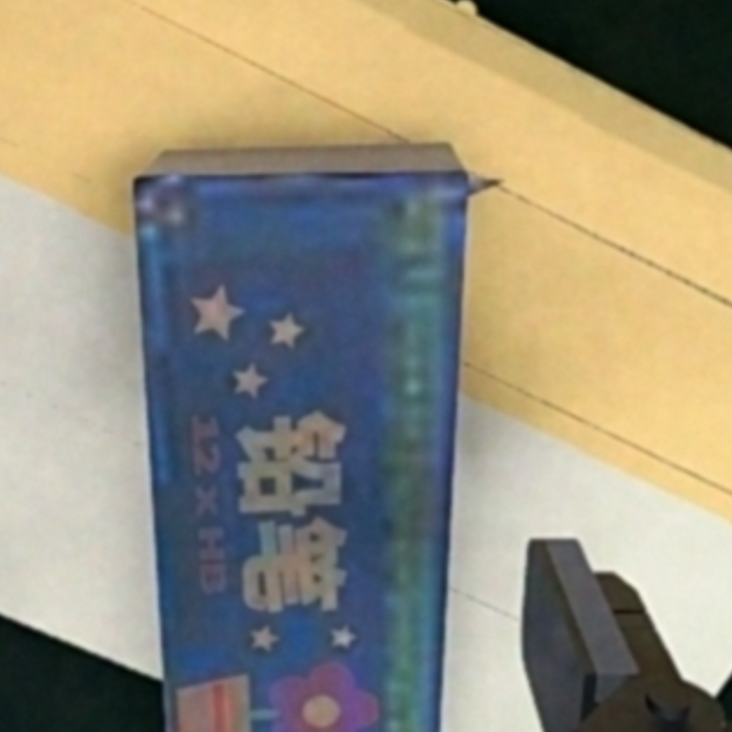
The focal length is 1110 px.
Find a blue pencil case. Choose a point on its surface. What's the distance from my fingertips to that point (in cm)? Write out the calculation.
Where the fingertips would meet: at (248, 572), depth: about 17.5 cm
Blue pencil case: at (343, 497), depth: about 19.6 cm
Ahead = object depth - fingertip depth = 19.6 - 17.5 = 2.1 cm
Right of the fingertips: about 1.6 cm
Down from the fingertips: about -1.0 cm
Straight-line distance = sqrt(ahead^2 + right^2 + down^2) = sqrt(2.1^2 + 1.6^2 + (-1.0)^2) = 2.8 cm
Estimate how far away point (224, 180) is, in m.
0.175
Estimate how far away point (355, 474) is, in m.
0.194
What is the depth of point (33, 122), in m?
0.201
